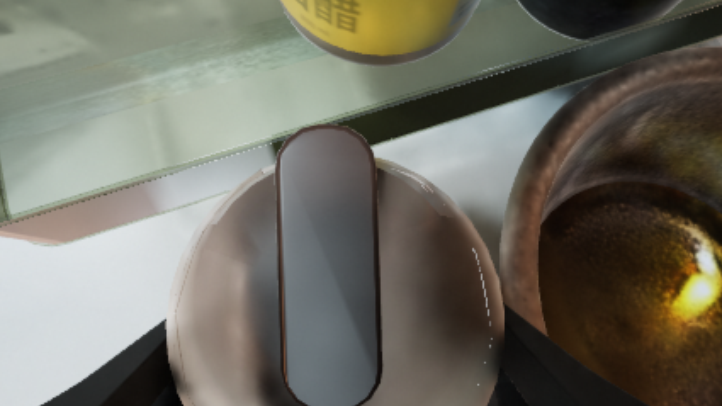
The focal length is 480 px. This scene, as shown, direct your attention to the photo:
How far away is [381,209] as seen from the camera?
77mm

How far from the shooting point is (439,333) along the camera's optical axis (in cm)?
7.7

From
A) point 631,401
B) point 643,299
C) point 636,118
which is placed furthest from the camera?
point 643,299

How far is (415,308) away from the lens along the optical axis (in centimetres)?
7.6

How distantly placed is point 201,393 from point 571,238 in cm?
21.8

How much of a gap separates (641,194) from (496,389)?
0.684ft

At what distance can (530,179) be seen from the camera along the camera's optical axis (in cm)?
17.6

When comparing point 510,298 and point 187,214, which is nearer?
point 510,298

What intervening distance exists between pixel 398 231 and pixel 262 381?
32mm

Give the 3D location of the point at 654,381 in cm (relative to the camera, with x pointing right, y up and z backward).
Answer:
(14.1, -8.5, -23.5)

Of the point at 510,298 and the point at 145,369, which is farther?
the point at 510,298

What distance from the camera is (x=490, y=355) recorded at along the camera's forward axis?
0.284 ft

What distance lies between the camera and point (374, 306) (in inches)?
2.93

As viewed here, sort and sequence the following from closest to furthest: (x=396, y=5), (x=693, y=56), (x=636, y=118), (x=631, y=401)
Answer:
(x=631, y=401) → (x=396, y=5) → (x=693, y=56) → (x=636, y=118)

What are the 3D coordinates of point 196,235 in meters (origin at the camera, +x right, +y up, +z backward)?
(-0.031, -0.006, -0.089)

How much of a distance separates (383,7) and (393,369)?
0.111m

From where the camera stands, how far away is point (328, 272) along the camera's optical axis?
0.074 metres

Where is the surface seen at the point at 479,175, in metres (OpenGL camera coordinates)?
(0.069, 0.016, -0.279)

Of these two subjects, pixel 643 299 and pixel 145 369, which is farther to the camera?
pixel 643 299

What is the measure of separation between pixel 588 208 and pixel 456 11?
15.0 cm

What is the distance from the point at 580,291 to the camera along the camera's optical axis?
0.246 meters

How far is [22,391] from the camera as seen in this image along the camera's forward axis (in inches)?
9.38
